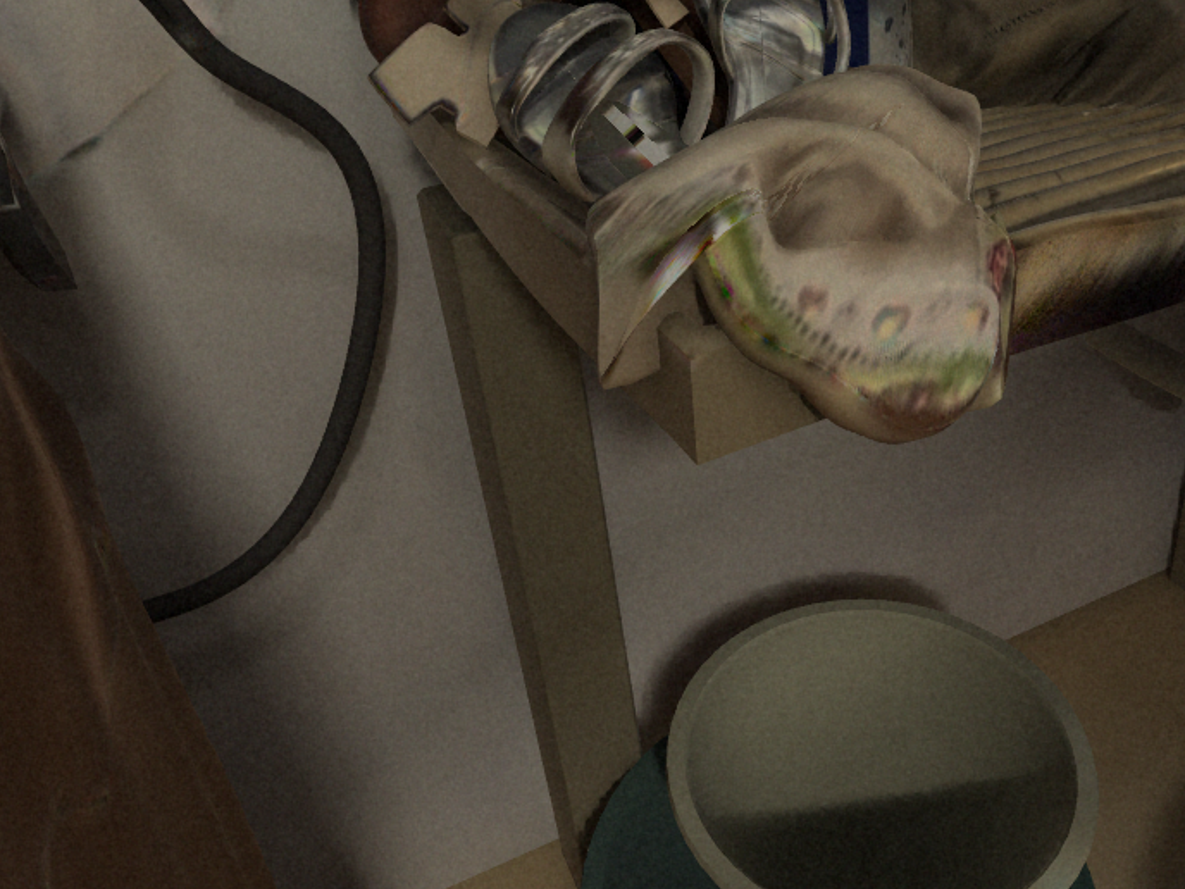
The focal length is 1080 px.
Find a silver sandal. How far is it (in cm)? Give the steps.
Pixel: (552, 102)
Opposite edges: (506, 137), (679, 32)
Apparent size = √((679 - 506)² + (137 - 32)²) = 202 px
Actual size ≈ 10.1 cm
Depth = focal length × actual size / apparent size = 1080 × 10.1 / 202 = 54.0 cm
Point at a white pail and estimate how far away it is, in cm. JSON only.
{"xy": [882, 839], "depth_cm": 107.2}
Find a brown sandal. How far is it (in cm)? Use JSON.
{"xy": [450, 9], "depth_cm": 59.2}
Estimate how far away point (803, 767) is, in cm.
104.0
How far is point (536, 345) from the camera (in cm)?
78.8
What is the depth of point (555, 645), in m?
0.919
